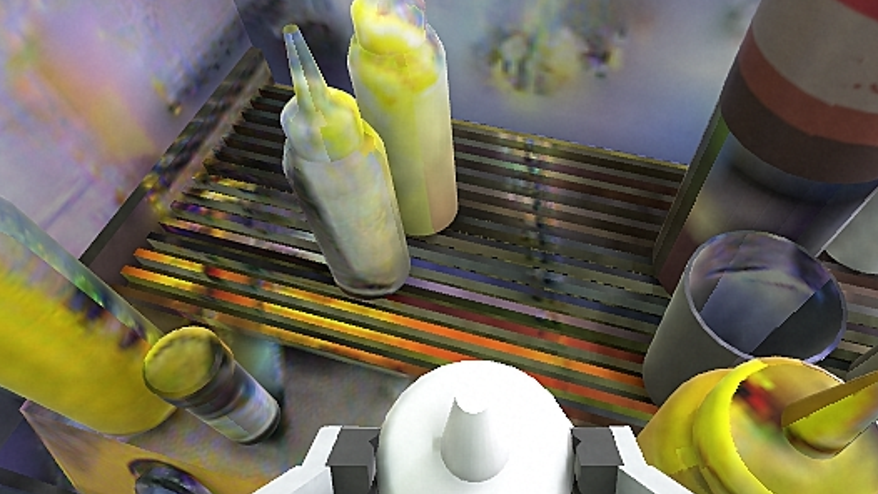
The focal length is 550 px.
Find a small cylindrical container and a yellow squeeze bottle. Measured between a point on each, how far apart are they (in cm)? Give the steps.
Small cylindrical container: pixel (186, 366), depth ≈ 25.0 cm
Yellow squeeze bottle: pixel (383, 52), depth ≈ 26.6 cm
Difference in the image plane ≈ 17.4 cm
Depth difference = 26.6 − 25.0 = 1.6 cm
Total distance = √(difference in the image plane² + depth difference²) = √(17.4² + 1.6²) = 17.5 cm
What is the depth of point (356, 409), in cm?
33.6
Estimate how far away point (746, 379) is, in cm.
15.3
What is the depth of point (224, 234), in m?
0.390
